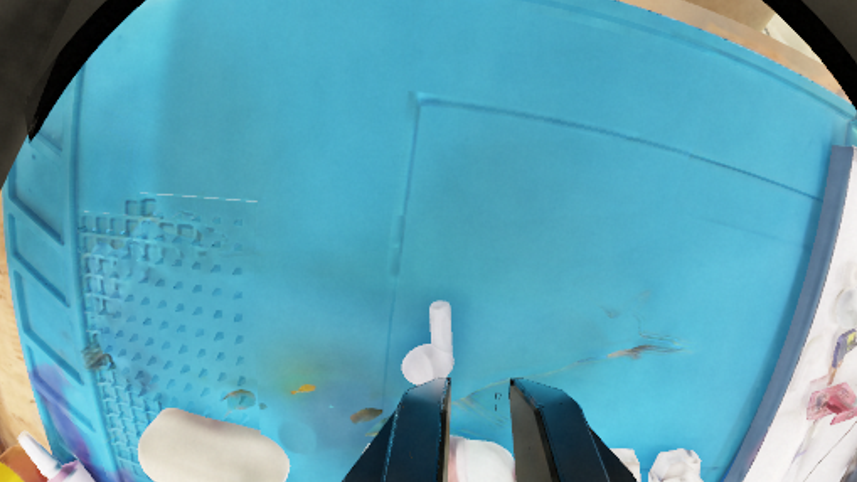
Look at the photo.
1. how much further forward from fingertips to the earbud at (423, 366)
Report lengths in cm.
About 2.3 cm
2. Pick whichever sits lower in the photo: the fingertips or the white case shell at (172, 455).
The white case shell at (172, 455)
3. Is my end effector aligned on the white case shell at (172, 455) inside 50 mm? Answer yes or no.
No
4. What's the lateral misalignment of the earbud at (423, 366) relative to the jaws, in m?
Left: 0.015 m
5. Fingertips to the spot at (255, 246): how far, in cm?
About 8.1 cm
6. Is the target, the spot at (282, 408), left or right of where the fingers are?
Left
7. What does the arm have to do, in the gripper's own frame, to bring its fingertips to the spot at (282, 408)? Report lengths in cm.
Left: 6.5 cm, then down: 3.0 cm, then forward: 2.7 cm
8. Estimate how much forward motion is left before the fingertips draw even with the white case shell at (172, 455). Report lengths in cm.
About 0.6 cm
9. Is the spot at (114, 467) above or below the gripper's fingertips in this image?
Below
